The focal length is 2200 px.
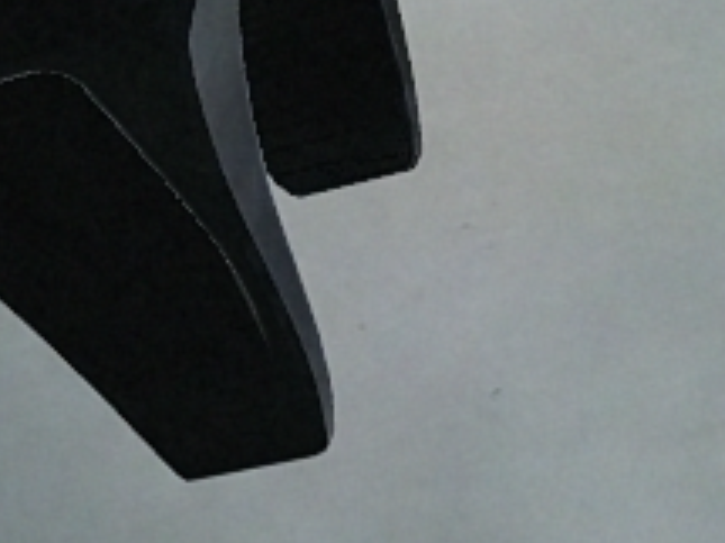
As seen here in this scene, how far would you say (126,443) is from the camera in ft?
1.329

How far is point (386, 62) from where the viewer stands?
0.986 ft

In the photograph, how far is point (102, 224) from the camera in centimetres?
24.7

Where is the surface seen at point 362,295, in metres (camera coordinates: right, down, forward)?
(0.000, 0.005, 0.443)

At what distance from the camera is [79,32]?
0.693 ft

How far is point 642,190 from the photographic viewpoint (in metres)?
0.476

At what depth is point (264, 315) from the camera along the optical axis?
0.247 metres

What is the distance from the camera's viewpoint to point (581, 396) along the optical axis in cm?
42.4

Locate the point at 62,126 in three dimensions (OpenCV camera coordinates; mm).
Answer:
(-33, -16, 240)

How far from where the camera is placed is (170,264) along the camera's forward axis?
0.248 metres

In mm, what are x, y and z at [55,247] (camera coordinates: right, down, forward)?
(-35, -3, 250)

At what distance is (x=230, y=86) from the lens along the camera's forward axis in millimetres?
232
